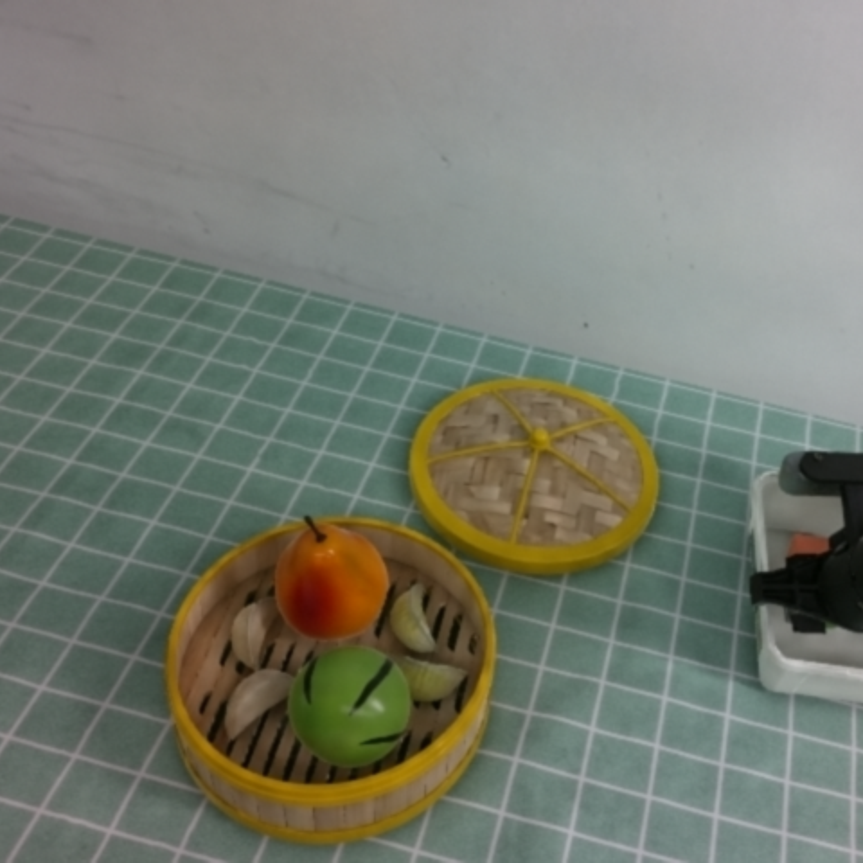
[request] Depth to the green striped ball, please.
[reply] About 614 millimetres
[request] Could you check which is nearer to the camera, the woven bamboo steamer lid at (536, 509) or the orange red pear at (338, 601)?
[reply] The orange red pear
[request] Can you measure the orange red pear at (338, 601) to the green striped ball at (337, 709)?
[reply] About 89 millimetres
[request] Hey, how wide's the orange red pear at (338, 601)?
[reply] About 79 millimetres
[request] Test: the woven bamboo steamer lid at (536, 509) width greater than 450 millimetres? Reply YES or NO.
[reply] NO
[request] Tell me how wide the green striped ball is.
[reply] About 73 millimetres
